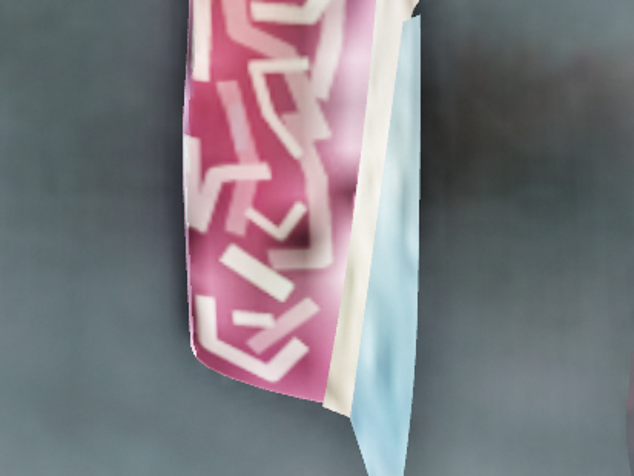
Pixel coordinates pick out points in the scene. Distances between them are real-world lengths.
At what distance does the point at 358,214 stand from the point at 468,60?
2.0 cm

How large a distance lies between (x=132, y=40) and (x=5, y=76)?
0.046ft

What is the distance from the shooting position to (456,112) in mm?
176

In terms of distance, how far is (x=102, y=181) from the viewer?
0.587 ft

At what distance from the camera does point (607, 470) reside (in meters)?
0.20

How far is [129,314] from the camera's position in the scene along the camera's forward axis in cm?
18.6

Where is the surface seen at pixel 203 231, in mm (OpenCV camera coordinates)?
(-12, -1, 175)

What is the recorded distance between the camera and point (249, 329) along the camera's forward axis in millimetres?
180

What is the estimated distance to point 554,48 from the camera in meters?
0.17

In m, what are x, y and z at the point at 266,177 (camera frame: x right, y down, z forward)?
(-0.005, -0.006, 0.171)

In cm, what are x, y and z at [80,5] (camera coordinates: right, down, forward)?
(-2.4, -2.4, 17.0)

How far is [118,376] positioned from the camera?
189 mm

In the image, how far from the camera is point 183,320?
186mm

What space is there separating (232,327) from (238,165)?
1.9 centimetres

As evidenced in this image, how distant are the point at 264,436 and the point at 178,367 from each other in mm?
13

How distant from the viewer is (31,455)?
19.4 centimetres
